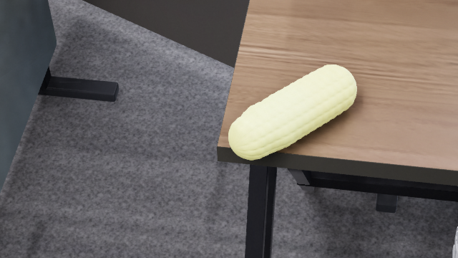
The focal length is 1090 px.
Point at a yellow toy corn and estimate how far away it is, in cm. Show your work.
Position in the image: (264, 127)
Opposite edges: (231, 147), (354, 78)
Size in the image = sqrt((354 - 231)^2 + (147 - 78)^2) = 141 px
Real size ≈ 9.4 cm
Depth = focal length * real size / size in the image = 1090 * 9.4 / 141 = 72.7 cm
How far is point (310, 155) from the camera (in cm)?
69.9
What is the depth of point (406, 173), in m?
0.696
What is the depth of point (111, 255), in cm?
153.0
